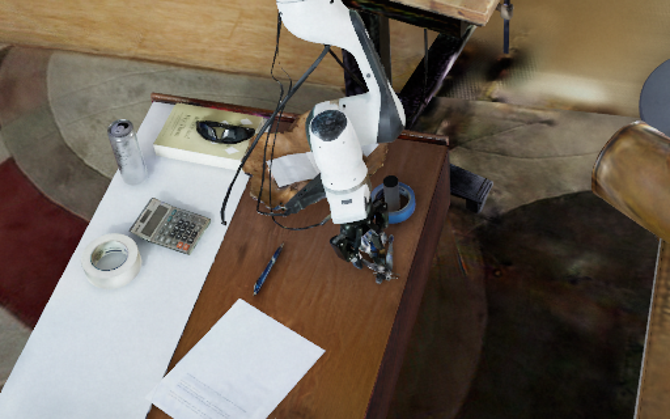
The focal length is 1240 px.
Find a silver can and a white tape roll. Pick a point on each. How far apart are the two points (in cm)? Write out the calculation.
Silver can: at (123, 148), depth: about 259.0 cm
White tape roll: at (92, 255), depth: about 252.6 cm
Gap across the image: about 22.8 cm
Depth gap = 259.0 - 252.6 = 6.4 cm
Total distance = sqrt(gap across the image^2 + depth gap^2) = sqrt(22.8^2 + 6.4^2) = 23.7 cm
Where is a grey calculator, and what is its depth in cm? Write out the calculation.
Position in the image: (164, 232)
Edge pixels: (138, 215), (200, 238)
Size in the image = sqrt((200 - 138)^2 + (238 - 215)^2) = 66 px
Real size: about 14.3 cm
Distance = focal length * real size / size in the image = 1240 * 14.3 / 66 = 268.7 cm
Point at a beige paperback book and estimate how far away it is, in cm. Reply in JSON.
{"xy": [176, 143], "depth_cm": 271.0}
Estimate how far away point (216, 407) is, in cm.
231.2
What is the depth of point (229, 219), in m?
2.601
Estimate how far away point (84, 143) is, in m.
3.343
